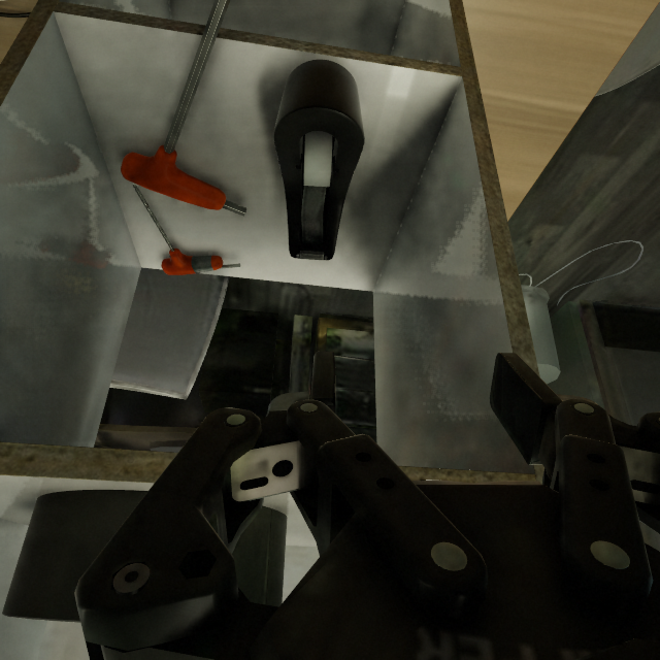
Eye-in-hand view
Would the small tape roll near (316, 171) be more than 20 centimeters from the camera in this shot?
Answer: Yes
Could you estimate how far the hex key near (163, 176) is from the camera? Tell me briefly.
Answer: Close to 41.5 centimeters.
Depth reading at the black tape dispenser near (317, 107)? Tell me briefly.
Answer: 29.8 centimeters or so.
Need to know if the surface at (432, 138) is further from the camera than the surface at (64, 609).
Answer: Yes
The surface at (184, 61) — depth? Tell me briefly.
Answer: 34.4 centimeters, roughly.
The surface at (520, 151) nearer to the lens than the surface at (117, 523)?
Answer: No
